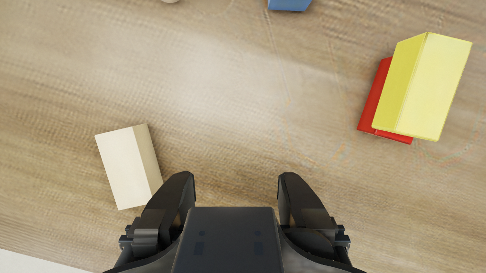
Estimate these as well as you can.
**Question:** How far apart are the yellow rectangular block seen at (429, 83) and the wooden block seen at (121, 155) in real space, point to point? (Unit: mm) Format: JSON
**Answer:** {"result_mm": 210}

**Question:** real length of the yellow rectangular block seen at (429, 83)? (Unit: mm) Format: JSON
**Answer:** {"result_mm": 61}

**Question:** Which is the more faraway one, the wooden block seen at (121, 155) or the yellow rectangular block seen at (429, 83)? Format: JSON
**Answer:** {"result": "wooden block"}

